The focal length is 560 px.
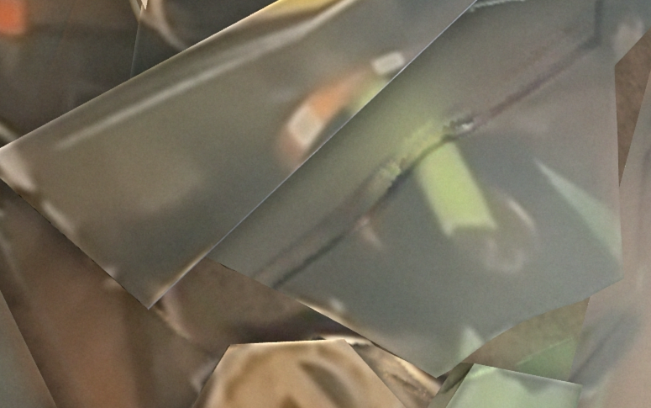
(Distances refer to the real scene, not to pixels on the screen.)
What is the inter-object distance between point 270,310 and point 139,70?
0.077 m

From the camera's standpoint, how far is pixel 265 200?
0.498ft

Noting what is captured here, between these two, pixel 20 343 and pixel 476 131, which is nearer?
pixel 20 343

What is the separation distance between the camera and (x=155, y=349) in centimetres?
15.6

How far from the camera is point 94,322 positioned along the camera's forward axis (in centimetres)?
15.4

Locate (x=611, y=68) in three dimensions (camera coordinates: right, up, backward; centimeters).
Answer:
(9.1, 4.3, -17.0)

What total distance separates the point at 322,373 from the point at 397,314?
0.027 meters

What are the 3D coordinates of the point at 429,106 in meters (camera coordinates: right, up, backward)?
(0.030, 0.028, -0.159)

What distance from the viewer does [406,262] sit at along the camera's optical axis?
6.07 inches

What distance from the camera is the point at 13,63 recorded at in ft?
0.553

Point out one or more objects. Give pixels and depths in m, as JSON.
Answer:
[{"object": "glossy grey plate", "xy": [123, 197], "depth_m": 0.143}]

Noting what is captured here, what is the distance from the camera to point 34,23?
17.4 cm

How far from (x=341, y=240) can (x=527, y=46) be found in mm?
84

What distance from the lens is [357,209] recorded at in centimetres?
15.4

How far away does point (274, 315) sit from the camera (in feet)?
0.546

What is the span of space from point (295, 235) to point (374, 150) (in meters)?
0.032
